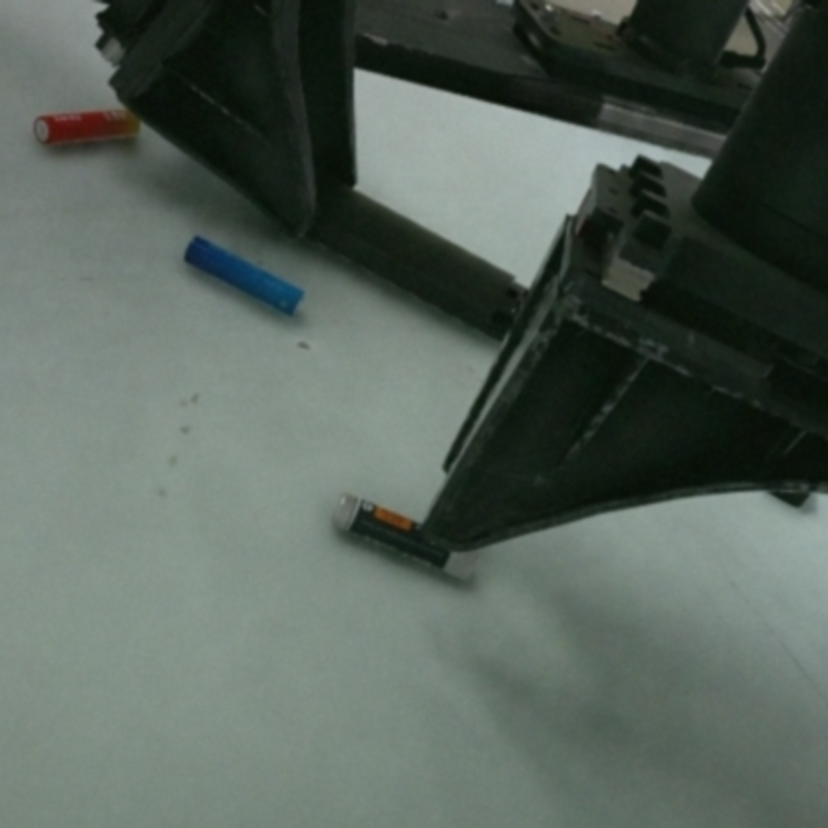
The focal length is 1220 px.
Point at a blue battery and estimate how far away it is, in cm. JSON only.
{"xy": [249, 285], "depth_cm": 42.0}
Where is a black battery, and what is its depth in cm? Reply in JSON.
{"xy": [395, 529], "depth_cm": 34.7}
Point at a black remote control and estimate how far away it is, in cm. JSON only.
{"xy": [379, 231], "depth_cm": 46.6}
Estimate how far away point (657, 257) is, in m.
0.26
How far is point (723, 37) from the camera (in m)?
0.74
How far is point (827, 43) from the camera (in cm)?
25.5
